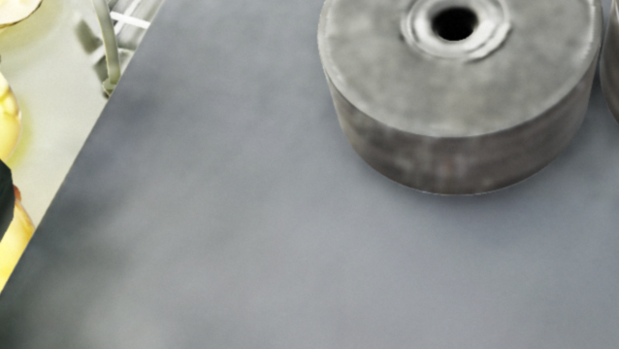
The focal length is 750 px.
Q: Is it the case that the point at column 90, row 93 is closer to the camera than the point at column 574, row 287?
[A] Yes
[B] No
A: B
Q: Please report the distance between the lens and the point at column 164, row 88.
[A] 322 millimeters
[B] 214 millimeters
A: A
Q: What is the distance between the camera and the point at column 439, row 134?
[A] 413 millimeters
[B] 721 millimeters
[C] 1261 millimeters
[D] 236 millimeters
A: D
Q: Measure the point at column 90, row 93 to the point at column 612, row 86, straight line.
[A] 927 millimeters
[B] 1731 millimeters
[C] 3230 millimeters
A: A
